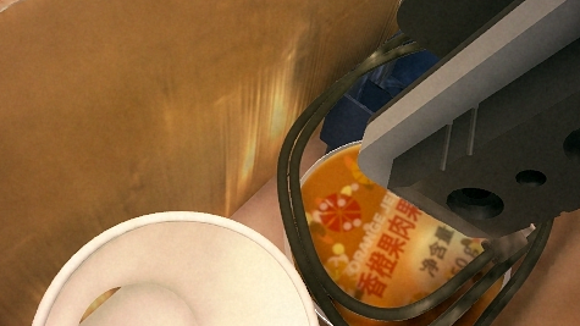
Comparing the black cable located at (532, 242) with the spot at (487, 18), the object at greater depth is the black cable located at (532, 242).
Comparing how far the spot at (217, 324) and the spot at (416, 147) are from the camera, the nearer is the spot at (416, 147).
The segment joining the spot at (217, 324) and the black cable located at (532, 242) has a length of 4.7in.
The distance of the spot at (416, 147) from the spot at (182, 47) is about 3.8in.
